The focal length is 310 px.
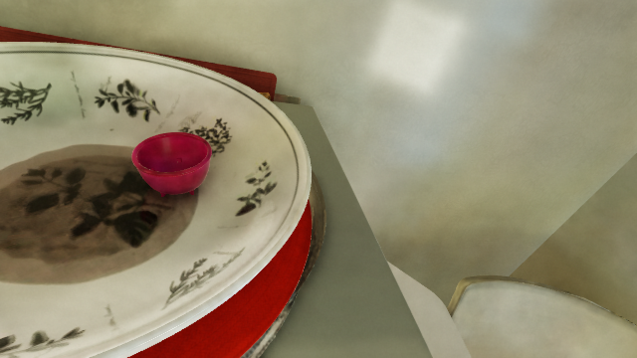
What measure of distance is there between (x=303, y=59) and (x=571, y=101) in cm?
57.2

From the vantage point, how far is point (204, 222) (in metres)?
0.248

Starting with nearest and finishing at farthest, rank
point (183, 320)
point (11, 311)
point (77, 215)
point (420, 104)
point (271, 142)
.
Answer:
point (183, 320) → point (11, 311) → point (77, 215) → point (271, 142) → point (420, 104)

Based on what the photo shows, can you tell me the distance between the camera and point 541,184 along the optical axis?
0.804 meters

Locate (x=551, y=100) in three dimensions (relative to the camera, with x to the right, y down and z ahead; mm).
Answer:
(478, -160, 637)

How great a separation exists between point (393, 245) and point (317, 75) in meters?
0.542

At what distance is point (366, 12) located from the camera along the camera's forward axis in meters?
0.472

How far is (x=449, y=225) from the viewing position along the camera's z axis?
85.1cm

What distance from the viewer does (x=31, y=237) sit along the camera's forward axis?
0.679 feet

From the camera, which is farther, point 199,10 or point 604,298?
point 604,298

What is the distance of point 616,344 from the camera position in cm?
65.5

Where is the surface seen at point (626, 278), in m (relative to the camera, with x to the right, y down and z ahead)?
(0.775, 0.252, 0.782)

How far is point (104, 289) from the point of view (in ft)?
0.620

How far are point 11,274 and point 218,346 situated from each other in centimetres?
13.0

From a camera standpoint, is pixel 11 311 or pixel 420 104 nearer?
pixel 11 311

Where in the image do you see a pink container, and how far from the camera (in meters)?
(160, 154), 0.277 meters

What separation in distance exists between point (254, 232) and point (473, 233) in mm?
843

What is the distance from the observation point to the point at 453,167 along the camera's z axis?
0.712m
